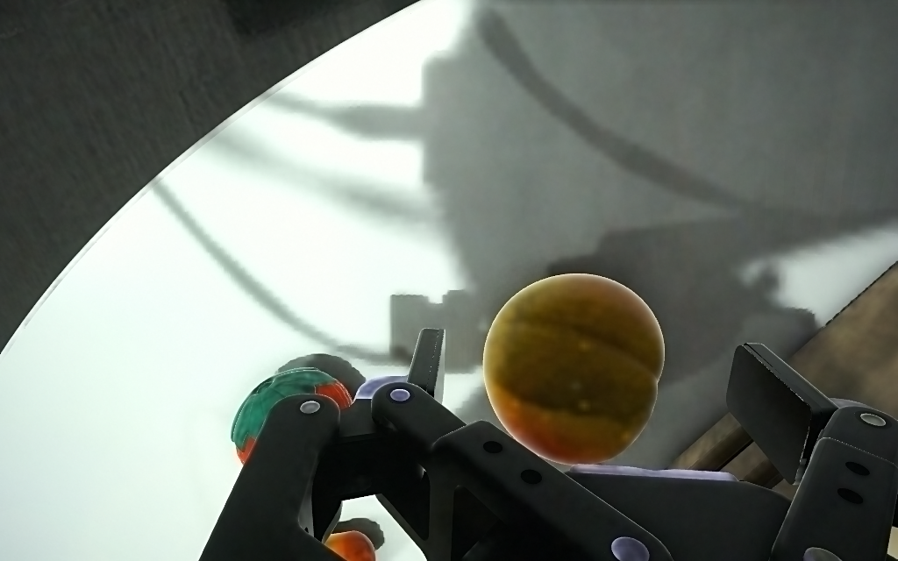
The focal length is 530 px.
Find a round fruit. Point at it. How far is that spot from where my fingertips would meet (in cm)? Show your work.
Where the fingertips would meet: at (577, 344), depth ≈ 17.1 cm
Round fruit: at (589, 360), depth ≈ 14.5 cm
Forward = object depth − fingertip depth = 14.5 − 17.1 = -2.6 cm
Right of the fingertips ≈ -0.3 cm
Down from the fingertips ≈ 0.1 cm
Total distance = √(forward² + right² + down²) = √((-2.6)² + (-0.3)² + 0.1²) = 2.6 cm
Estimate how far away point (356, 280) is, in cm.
20.2
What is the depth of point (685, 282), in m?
0.197
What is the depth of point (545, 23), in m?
0.172
